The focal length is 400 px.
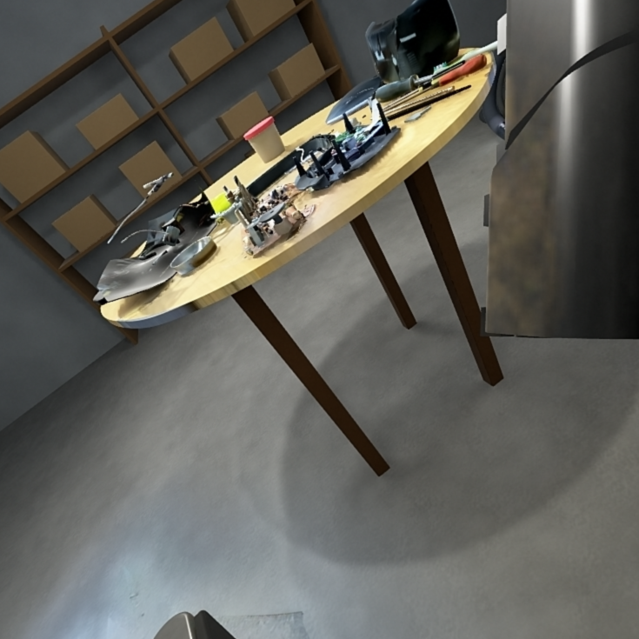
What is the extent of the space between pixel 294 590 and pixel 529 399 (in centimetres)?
83.6

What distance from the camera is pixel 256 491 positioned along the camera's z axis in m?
1.349

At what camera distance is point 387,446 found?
47.87 inches

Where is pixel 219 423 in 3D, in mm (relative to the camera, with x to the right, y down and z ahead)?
(-449, 478, 1774)

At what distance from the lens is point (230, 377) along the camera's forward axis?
6.657 ft

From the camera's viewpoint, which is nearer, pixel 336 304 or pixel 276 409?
pixel 276 409

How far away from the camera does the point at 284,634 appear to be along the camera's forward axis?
3.058 feet

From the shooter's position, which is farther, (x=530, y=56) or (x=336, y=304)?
(x=336, y=304)

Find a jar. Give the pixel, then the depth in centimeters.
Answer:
(264, 142), 112.6 centimeters

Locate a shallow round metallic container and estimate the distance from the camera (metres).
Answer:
[186, 265], 0.743 metres

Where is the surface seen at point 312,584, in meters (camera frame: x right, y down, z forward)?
(-0.018, 0.710, 0.995)

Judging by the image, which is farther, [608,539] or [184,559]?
[184,559]

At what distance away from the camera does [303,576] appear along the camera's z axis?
1.024 m

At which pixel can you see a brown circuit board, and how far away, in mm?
(276, 222), 619 mm

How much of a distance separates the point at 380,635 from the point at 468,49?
1.295 meters

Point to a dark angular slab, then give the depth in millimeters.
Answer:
(352, 96), 1093 millimeters

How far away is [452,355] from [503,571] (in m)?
0.708

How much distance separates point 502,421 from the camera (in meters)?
1.085

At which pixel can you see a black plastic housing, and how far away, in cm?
(360, 140), 71.6 cm

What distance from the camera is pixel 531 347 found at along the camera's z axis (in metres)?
1.228

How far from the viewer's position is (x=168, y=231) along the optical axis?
2.803 ft

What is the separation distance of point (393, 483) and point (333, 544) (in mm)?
238
